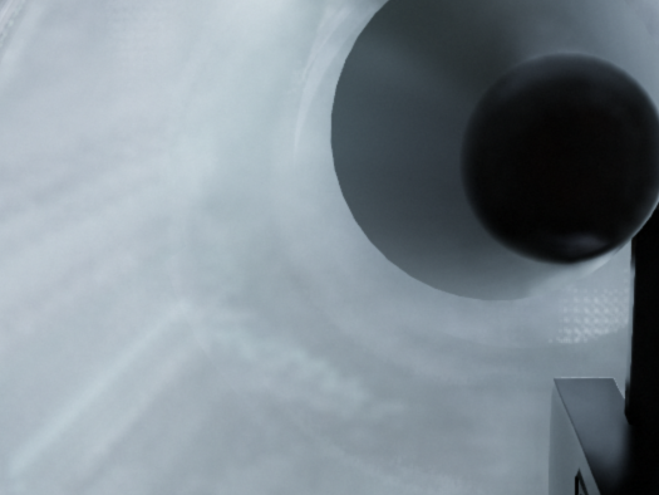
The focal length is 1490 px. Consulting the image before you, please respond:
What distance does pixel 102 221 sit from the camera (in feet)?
0.53

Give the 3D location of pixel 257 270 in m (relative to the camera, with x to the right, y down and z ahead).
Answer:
(-0.009, 0.003, 0.184)

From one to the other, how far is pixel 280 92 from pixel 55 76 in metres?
0.04

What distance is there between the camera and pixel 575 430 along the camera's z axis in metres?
0.15

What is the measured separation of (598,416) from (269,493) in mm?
47

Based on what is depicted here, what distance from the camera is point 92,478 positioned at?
0.17 metres

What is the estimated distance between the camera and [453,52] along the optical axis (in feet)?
0.46

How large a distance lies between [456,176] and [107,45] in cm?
3.8

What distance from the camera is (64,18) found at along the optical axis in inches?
5.39

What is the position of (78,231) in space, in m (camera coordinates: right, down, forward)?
(-0.026, -0.002, 0.159)

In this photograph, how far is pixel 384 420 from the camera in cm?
19.3

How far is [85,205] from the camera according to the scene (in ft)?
0.52

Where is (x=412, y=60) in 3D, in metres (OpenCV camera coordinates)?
(0.008, -0.018, 0.146)

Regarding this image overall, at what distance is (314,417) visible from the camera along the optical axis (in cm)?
19.0

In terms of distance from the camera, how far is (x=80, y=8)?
0.452 ft
